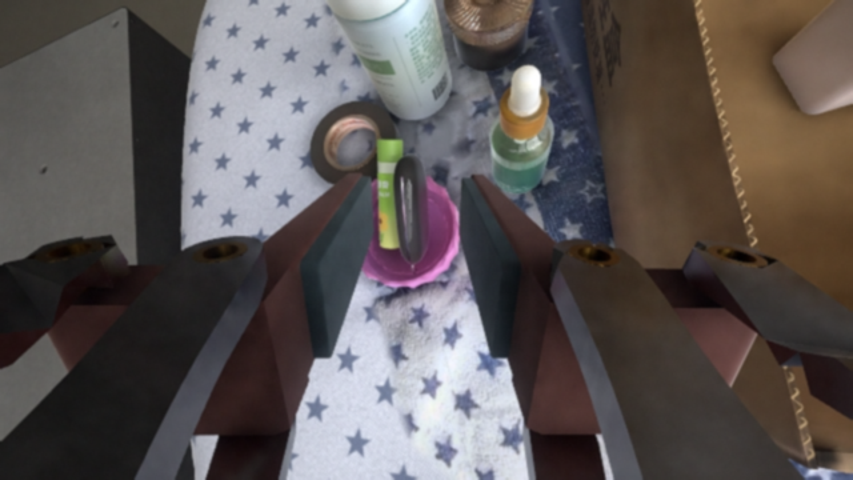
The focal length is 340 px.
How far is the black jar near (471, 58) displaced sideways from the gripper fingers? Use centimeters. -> right by 3.4cm
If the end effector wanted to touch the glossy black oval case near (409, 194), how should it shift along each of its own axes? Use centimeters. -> left by 0.4cm; down by 1.4cm; forward by 6.5cm
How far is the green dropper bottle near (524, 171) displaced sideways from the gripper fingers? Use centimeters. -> right by 5.3cm
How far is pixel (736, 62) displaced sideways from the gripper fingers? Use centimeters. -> right by 18.0cm
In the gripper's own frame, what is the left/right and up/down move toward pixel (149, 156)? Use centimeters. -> left by 30.8cm; down by 3.3cm
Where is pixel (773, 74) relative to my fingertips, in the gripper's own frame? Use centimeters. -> right by 19.6cm; up by 4.3cm; forward by 10.0cm
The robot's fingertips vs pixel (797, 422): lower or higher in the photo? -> higher
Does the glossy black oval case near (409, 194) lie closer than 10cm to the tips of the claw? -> yep
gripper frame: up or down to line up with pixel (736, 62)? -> up
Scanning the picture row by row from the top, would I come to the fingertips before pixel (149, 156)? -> nope
